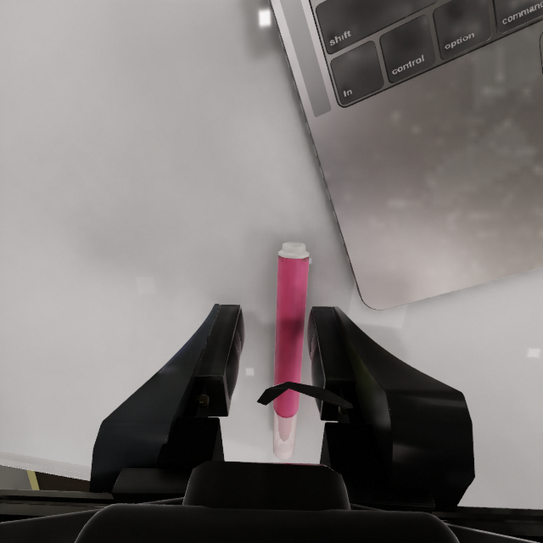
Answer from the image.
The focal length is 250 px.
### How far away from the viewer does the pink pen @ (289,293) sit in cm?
12.0 centimeters

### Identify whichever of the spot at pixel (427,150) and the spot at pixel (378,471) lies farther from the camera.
the spot at pixel (427,150)

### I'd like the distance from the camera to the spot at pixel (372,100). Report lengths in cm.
9.8 centimeters

